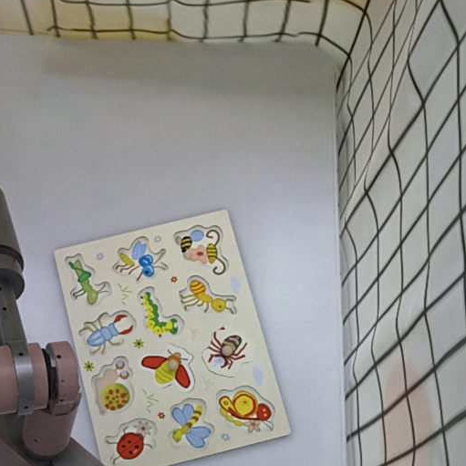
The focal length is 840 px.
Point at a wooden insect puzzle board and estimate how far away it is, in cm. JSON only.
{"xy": [185, 265], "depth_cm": 105.0}
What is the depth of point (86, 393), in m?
1.00
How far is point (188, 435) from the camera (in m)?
0.98
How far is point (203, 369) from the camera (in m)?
1.01
